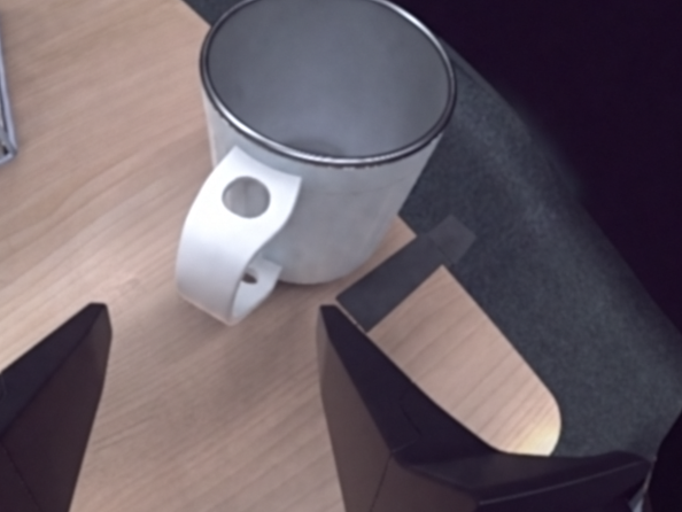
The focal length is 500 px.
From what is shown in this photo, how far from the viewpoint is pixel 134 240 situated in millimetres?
219

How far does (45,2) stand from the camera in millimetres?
280

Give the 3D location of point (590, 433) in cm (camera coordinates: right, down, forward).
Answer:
(52.5, 36.7, 90.8)

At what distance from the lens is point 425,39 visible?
0.544ft

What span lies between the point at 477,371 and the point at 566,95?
85.7cm

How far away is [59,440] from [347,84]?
0.180 m

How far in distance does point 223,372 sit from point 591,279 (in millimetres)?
1065

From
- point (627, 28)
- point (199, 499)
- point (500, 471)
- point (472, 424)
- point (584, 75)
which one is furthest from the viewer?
point (584, 75)

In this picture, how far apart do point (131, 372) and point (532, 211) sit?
107.0cm

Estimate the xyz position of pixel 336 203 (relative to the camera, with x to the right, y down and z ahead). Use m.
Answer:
(-0.001, -0.016, 0.154)

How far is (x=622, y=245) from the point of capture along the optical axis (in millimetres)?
917

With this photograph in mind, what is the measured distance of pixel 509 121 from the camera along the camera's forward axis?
122.2 cm

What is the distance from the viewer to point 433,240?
0.273 m

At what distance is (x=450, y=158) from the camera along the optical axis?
113.1cm

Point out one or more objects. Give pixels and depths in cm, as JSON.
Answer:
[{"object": "white mug", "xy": [354, 117], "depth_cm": 22.4}]

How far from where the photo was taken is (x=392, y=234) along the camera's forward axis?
0.244 meters

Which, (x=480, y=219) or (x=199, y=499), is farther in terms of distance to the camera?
(x=480, y=219)

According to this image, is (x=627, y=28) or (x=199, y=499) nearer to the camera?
(x=199, y=499)
